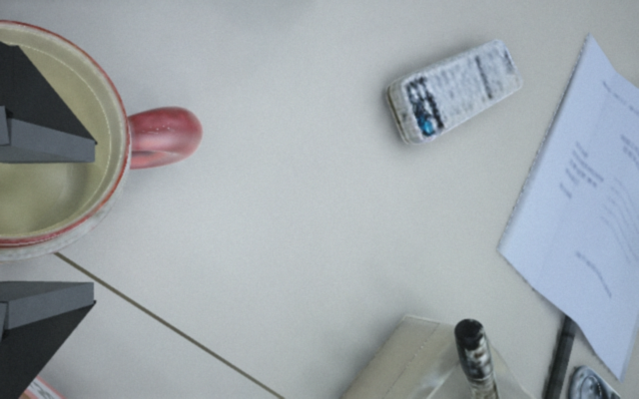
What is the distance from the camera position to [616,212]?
0.570 metres

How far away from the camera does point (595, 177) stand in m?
0.568

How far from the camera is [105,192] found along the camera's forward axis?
21.6 centimetres

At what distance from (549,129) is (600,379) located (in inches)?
9.53

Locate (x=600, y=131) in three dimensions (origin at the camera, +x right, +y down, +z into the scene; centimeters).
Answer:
(29.1, -7.1, 58.8)

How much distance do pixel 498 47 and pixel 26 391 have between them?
41.7cm

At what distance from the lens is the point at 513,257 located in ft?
1.608

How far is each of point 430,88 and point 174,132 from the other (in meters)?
0.229

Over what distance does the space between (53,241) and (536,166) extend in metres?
0.432

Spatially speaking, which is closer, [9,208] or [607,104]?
[9,208]

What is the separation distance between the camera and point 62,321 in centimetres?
14.2

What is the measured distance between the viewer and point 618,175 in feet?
1.909

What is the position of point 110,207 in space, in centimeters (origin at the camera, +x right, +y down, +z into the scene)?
(-8.5, 0.3, 23.0)

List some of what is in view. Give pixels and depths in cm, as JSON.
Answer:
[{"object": "white rounded rectangular box", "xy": [418, 106], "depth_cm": 41.0}, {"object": "marker", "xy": [477, 356], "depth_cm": 32.6}]

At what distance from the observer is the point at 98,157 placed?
10.68 inches

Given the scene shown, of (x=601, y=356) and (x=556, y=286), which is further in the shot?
(x=601, y=356)

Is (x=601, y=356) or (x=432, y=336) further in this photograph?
(x=601, y=356)

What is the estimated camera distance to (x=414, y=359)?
14.54 inches
